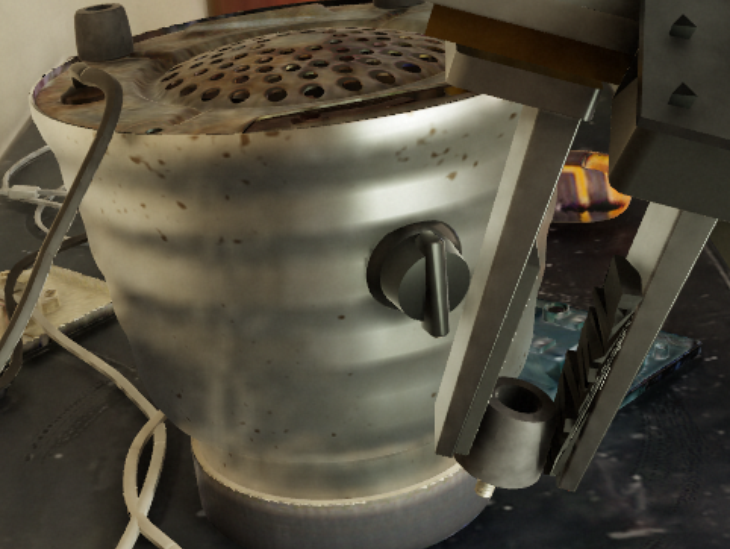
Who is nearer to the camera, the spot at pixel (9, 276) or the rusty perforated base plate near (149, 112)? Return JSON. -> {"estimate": "rusty perforated base plate near (149, 112)"}
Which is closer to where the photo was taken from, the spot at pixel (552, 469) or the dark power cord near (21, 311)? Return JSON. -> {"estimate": "spot at pixel (552, 469)"}
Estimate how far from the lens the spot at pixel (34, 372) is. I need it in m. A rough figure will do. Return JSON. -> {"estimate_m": 0.58}
